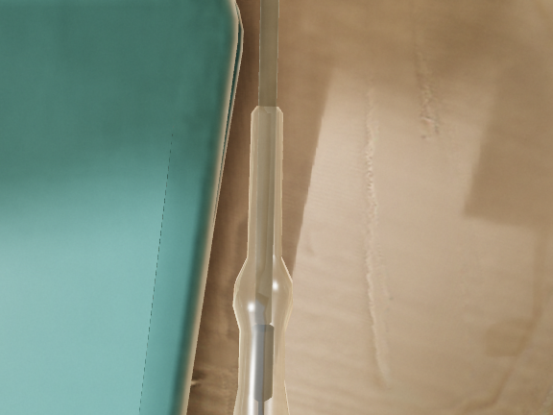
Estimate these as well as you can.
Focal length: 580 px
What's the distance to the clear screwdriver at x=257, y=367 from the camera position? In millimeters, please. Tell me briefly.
It's roughly 85 mm from the lens.
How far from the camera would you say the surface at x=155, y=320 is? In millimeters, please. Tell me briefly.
127 mm, roughly.
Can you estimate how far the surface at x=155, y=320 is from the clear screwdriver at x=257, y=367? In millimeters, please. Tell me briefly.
The distance is about 48 mm.
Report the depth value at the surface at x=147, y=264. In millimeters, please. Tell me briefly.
It's about 123 mm away.
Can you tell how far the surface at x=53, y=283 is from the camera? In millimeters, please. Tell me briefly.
It's roughly 125 mm from the lens.
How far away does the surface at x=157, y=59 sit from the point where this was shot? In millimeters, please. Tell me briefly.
112 mm from the camera.
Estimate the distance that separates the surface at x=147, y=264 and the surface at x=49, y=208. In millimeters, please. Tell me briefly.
I get 23 mm.
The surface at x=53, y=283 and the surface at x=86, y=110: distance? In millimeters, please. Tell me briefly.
38 mm or so.
